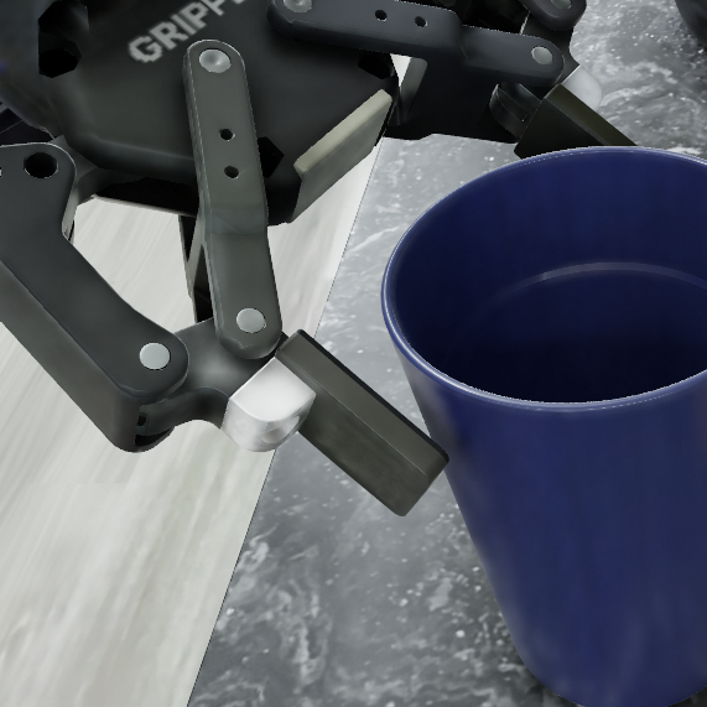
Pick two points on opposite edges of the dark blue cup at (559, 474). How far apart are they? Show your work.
True size ≈ 12.6 cm
Edge pixels: (528, 669), (612, 146)
Size in the image = √((612 - 528)² + (669 - 146)²) = 530 px
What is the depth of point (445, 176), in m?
0.471
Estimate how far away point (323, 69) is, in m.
0.246
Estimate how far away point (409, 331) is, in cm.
24.0
